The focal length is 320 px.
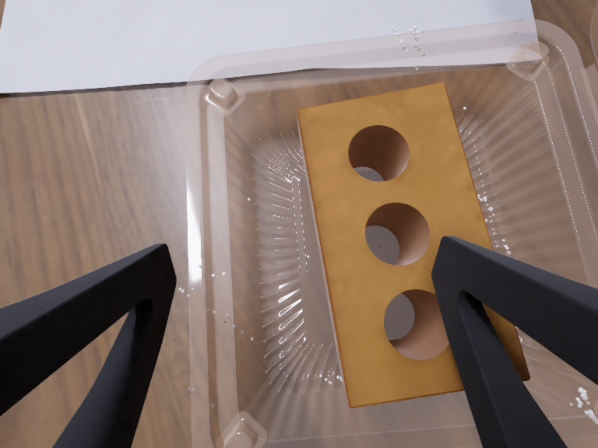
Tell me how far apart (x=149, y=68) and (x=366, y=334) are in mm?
163

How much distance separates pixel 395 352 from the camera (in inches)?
3.77

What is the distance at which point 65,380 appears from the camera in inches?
5.45

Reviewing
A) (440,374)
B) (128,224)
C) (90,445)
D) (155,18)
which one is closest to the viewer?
(90,445)

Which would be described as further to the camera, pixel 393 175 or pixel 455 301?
pixel 393 175

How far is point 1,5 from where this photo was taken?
181 millimetres

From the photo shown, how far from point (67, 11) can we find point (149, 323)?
19.4 centimetres

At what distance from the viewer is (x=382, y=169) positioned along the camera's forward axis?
141mm

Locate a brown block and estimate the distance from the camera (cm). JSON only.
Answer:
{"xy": [343, 204], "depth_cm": 10.6}

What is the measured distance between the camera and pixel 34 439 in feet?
0.441

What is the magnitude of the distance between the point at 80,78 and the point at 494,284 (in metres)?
0.202

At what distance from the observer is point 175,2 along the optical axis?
0.173m

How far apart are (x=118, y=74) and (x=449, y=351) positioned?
0.632 feet

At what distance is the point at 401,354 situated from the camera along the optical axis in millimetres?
96

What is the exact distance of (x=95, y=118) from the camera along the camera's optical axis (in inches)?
6.44

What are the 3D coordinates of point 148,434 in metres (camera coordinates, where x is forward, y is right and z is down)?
(0.133, -0.062, 0.087)

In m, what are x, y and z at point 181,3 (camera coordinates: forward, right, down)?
(0.173, -0.063, -0.119)

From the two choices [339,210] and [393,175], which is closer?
[339,210]
